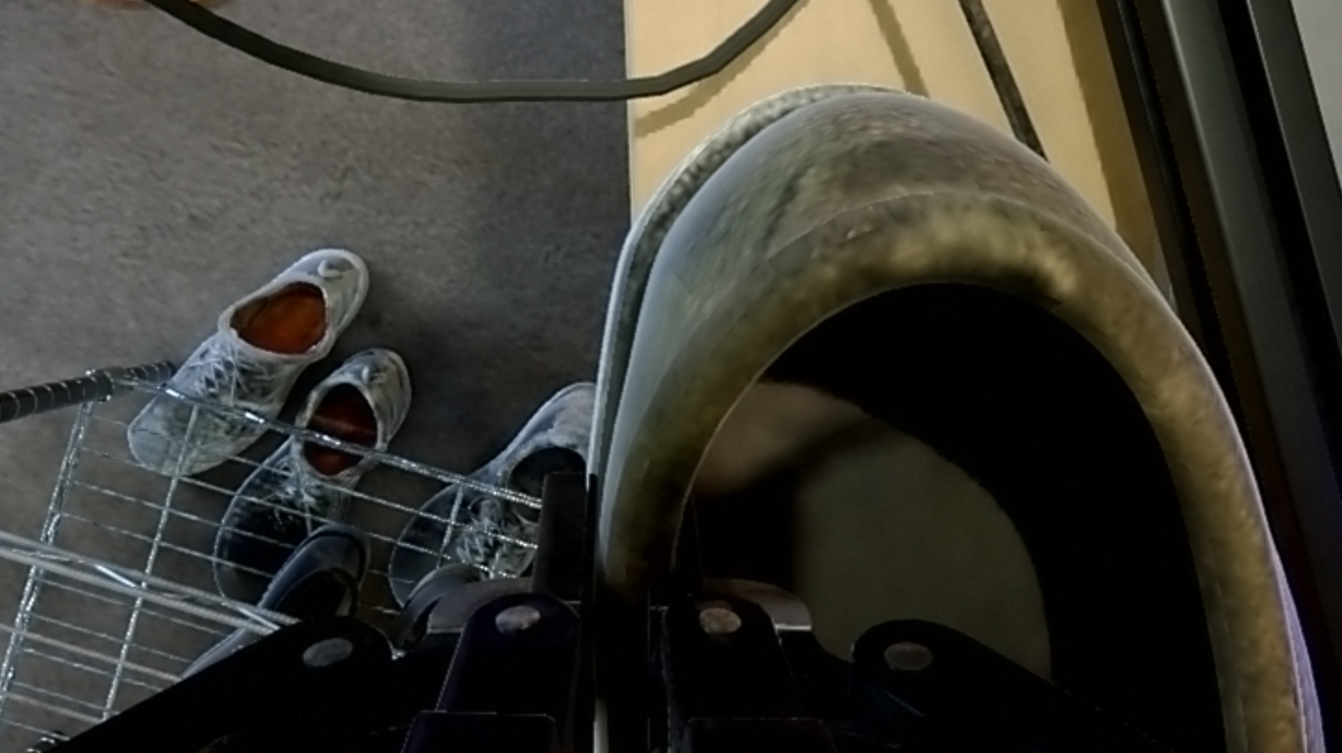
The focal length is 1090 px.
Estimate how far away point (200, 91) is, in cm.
110.3
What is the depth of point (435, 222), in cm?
110.0
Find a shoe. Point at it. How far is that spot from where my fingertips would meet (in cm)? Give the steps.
Where the fingertips would meet: pixel (617, 545), depth ~ 16.1 cm
Shoe: pixel (293, 333), depth ~ 106.7 cm
Ahead = object depth - fingertip depth = 106.7 - 16.1 = 90.6 cm
Right of the fingertips ~ -30.9 cm
Down from the fingertips ~ 4.3 cm
Distance = sqrt(ahead**2 + right**2 + down**2) = sqrt(90.6**2 + (-30.9)**2 + 4.3**2) = 95.8 cm
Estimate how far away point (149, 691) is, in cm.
109.0
